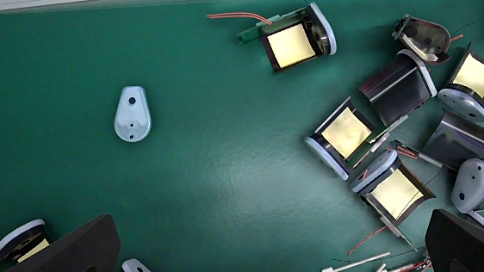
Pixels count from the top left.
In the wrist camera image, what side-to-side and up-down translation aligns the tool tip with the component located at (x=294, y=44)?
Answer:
right 1.7cm, up 1.9cm
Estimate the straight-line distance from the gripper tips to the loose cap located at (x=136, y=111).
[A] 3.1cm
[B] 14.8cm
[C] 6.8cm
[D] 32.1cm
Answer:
B
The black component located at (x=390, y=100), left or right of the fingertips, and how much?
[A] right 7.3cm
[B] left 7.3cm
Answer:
A
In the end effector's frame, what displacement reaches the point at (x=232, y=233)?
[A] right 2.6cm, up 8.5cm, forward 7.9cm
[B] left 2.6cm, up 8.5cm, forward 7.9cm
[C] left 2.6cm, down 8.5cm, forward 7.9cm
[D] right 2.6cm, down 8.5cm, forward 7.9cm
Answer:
C
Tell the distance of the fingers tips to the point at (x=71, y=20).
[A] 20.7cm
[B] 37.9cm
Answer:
A
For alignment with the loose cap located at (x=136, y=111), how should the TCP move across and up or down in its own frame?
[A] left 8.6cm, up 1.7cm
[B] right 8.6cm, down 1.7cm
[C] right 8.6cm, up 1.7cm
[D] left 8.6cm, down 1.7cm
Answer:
D
